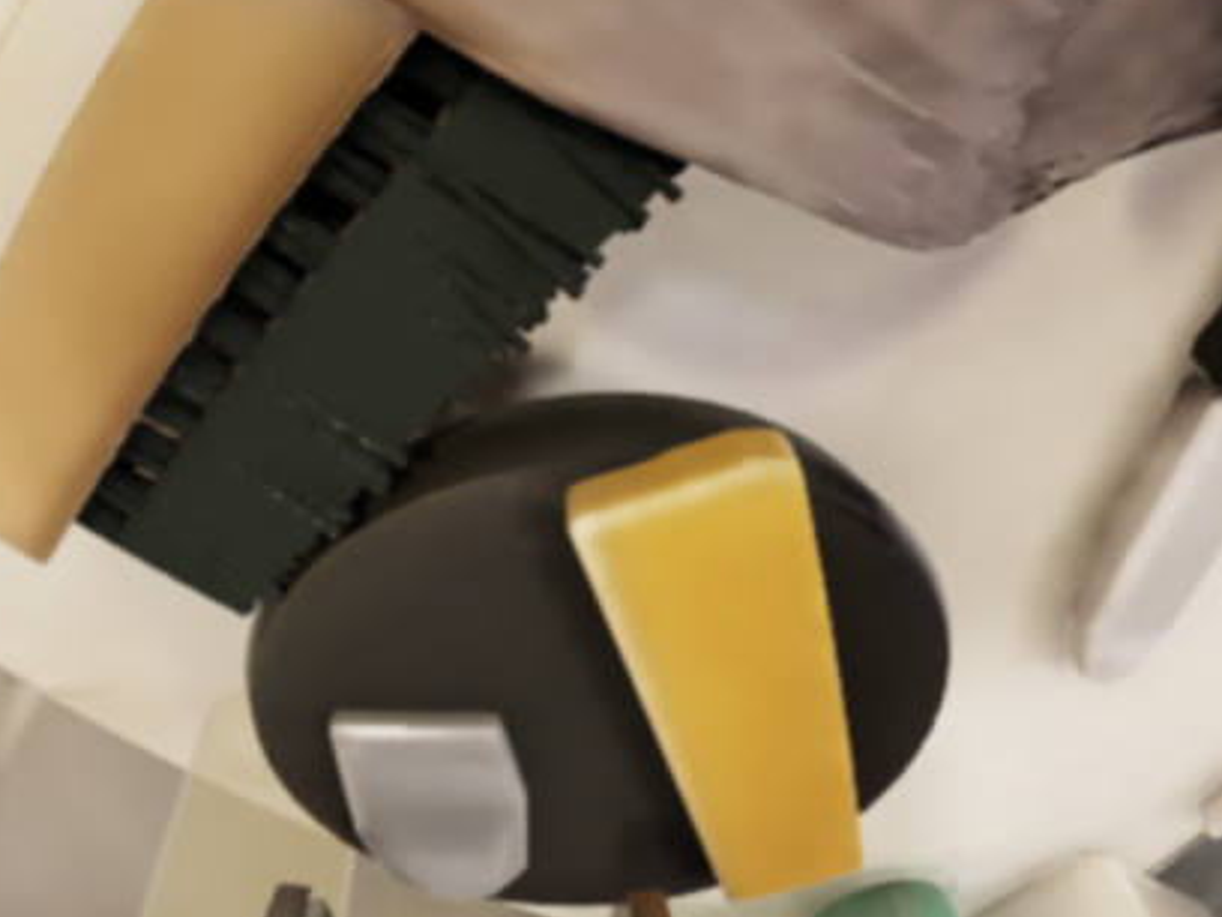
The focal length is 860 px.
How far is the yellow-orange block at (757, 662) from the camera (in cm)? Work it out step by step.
Physical span ≈ 2.3 cm
Endpoints: (641, 699), (832, 639)
Span in pixels = √((832 - 641)² + (699 - 639)²) = 200 px
Depth = focal length × physical span / span in pixels = 860 × 2.3 / 200 = 9.9 cm
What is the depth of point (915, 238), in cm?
6.4
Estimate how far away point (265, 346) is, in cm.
7.5
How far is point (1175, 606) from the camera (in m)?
0.135
